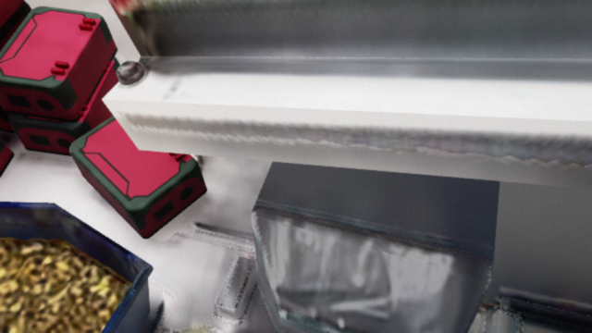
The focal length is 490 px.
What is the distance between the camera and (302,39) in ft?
0.815

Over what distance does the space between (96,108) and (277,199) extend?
237 mm

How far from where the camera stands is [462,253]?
0.314 m

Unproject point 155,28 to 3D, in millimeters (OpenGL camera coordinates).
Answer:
(-77, 76, -271)

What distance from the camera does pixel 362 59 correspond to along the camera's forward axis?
246 mm

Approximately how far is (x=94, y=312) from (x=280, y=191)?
159mm

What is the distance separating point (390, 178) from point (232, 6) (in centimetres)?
16.7

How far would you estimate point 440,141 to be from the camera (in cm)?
22.7

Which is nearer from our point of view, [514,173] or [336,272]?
[514,173]

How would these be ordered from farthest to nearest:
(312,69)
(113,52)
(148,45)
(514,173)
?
(113,52) > (148,45) > (312,69) > (514,173)

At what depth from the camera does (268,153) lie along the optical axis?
0.274 m

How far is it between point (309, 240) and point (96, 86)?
10.95 inches

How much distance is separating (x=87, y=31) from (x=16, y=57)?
64mm

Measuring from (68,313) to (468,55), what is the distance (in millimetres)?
314

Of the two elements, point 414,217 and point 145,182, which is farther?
point 145,182

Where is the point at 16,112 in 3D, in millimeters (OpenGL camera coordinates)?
(-257, 50, -450)

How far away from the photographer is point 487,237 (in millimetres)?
321

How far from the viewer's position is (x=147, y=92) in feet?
0.891

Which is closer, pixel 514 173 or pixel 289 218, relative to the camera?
pixel 514 173

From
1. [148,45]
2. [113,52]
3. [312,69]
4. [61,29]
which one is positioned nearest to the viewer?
[312,69]

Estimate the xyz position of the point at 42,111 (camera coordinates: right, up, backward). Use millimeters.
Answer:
(-229, 50, -442)

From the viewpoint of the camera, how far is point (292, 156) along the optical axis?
270 mm

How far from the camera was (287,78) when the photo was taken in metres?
0.252
